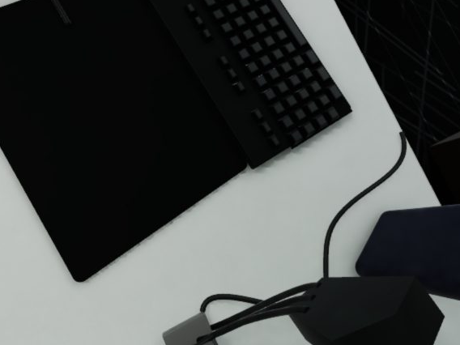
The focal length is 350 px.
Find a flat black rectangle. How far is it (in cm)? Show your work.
Position in the image: (119, 150)
Edges: (6, 157), (182, 59)
Size in the image = √((182 - 6)² + (157 - 59)²) = 201 px
Actual size ≈ 21.9 cm
Distance = focal length · actual size / size in the image = 350 · 21.9 / 201 = 38.1 cm
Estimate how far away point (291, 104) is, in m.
0.423
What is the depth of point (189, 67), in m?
0.422
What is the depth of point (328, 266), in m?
0.408
